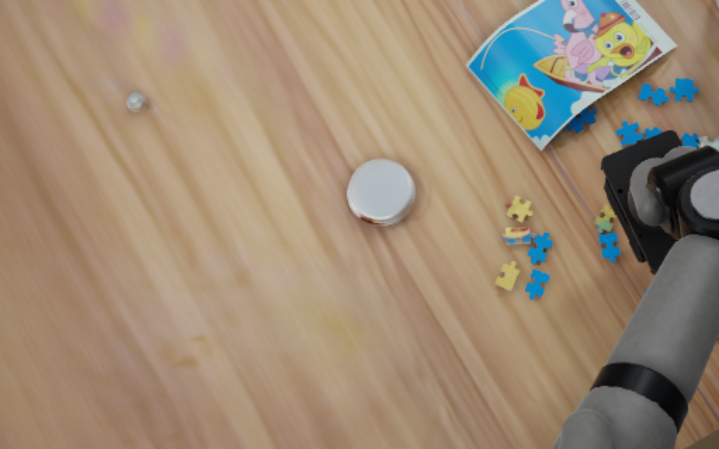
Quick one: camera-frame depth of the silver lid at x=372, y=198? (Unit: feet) Close to 5.3 ft.
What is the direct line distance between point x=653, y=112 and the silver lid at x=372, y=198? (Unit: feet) The distance is about 0.8 ft.
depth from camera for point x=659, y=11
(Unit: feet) 5.5 ft, roughly.
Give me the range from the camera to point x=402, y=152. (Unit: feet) Estimated at 5.4 ft.
